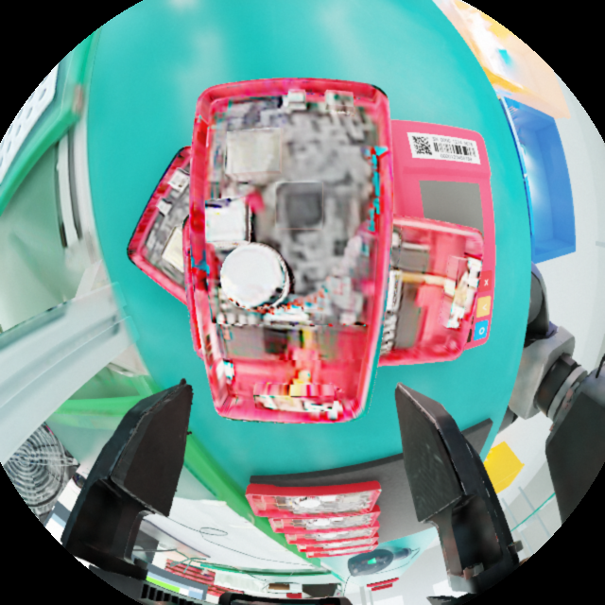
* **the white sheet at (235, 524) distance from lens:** 18.1 cm
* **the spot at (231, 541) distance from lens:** 21.0 cm
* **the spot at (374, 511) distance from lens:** 18.1 cm
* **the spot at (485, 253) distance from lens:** 9.8 cm
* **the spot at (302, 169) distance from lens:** 6.5 cm
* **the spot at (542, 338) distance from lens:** 20.2 cm
